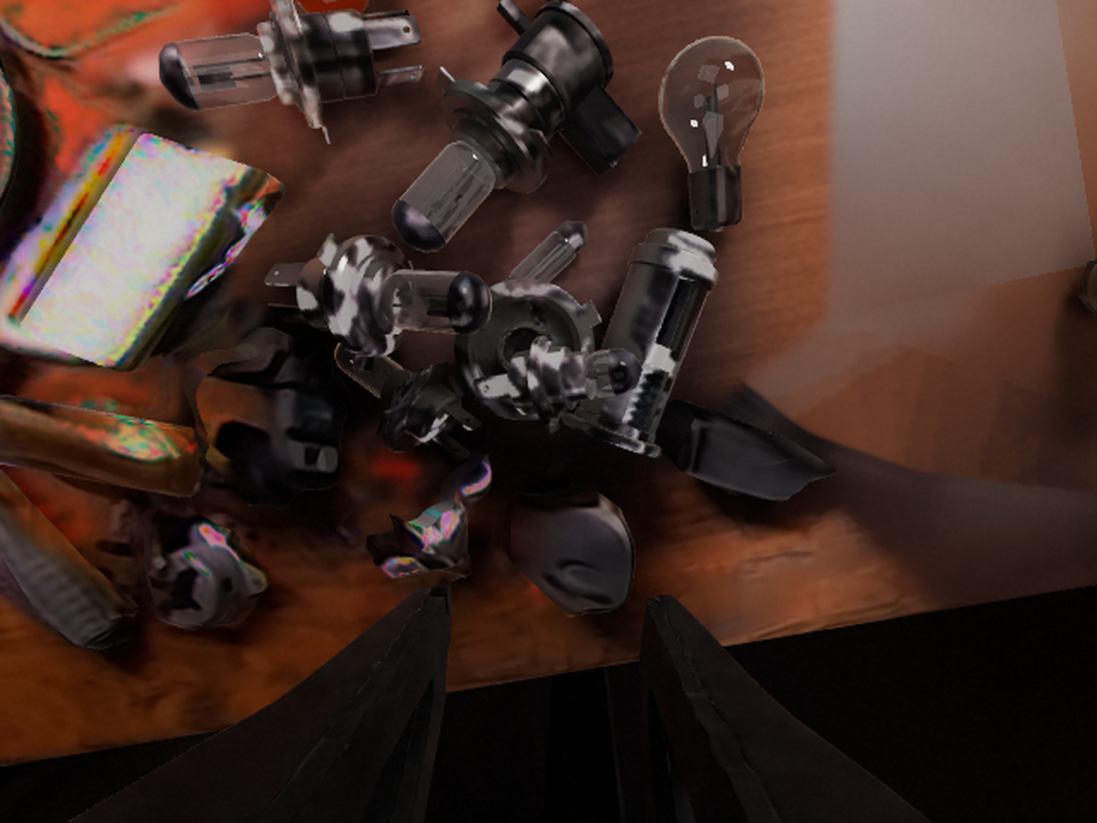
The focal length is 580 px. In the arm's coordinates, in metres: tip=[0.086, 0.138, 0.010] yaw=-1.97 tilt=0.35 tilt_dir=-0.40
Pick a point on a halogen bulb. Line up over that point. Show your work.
Halogen bulb: pixel (304, 78)
Spot straight below the gripper: (556, 503)
Gap right in the picture ≈ -0.071 m
Gap up in the picture ≈ 0.117 m
Picture right, in the arm's axes = (cos(yaw), sin(yaw)) = (cos(-1.97), sin(-1.97)) = (-0.389, -0.921)
Picture up, in the arm's axes = (-sin(yaw), cos(yaw)) = (0.921, -0.389)
Move = gap right · picture right + gap up · picture up = -0.071 · (-0.389, -0.921) + 0.117 · (0.921, -0.389) = (0.135, 0.020) m
New position = tip + move = (0.086, 0.138) + (0.135, 0.020) = (0.221, 0.158) m
Distance to move = √(0.135² + 0.020²) = 0.136 m
Already lined up (within 0.02 m)? 0.136 ≥ 0.02, so no
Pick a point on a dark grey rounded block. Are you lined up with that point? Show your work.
Dark grey rounded block: pixel (559, 547)
Spot straight below the gripper: (556, 503)
Gap right in the picture ≈ 0.001 m
Gap up in the picture ≈ -0.013 m
Picture right, in the arm's axes = (cos(yaw), sin(yaw)) = (cos(-1.97), sin(-1.97)) = (-0.389, -0.921)
Picture up, in the arm's axes = (-sin(yaw), cos(yaw)) = (0.921, -0.389)
Move = gap right · picture right + gap up · picture up = 0.001 · (-0.389, -0.921) + (-0.013) · (0.921, -0.389) = (-0.012, 0.004) m
New position = tip + move = (0.086, 0.138) + (-0.012, 0.004) = (0.074, 0.142) m
Distance to move = √((-0.012)² + 0.004²) = 0.013 m
Lined up (within 0.02 m)? 0.013 < 0.02, so yes
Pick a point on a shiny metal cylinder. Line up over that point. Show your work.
Shiny metal cylinder: pixel (647, 323)
Spot straight below the gripper: (556, 503)
Gap right in the picture ≈ 0.024 m
Gap up in the picture ≈ 0.054 m
Picture right, in the arm's axes = (cos(yaw), sin(yaw)) = (cos(-1.97), sin(-1.97)) = (-0.389, -0.921)
Picture up, in the arm's axes = (-sin(yaw), cos(yaw)) = (0.921, -0.389)
Move = gap right · picture right + gap up · picture up = 0.024 · (-0.389, -0.921) + 0.054 · (0.921, -0.389) = (0.040, -0.043) m
New position = tip + move = (0.086, 0.138) + (0.040, -0.043) = (0.126, 0.095) m
Distance to move = √(0.040² + (-0.043)²) = 0.059 m
Already lined up (within 0.02 m)? 0.059 ≥ 0.02, so no
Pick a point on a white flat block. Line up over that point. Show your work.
White flat block: pixel (187, 196)
Spot straight below the gripper: (556, 503)
Gap right in the picture ≈ -0.117 m
Gap up in the picture ≈ 0.090 m
Picture right, in the arm's axes = (cos(yaw), sin(yaw)) = (cos(-1.97), sin(-1.97)) = (-0.389, -0.921)
Picture up, in the arm's axes = (-sin(yaw), cos(yaw)) = (0.921, -0.389)
Move = gap right · picture right + gap up · picture up = -0.117 · (-0.389, -0.921) + 0.090 · (0.921, -0.389) = (0.128, 0.073) m
New position = tip + move = (0.086, 0.138) + (0.128, 0.073) = (0.214, 0.211) m
Distance to move = √(0.128² + 0.073²) = 0.147 m
Already lined up (within 0.02 m)? 0.147 ≥ 0.02, so no
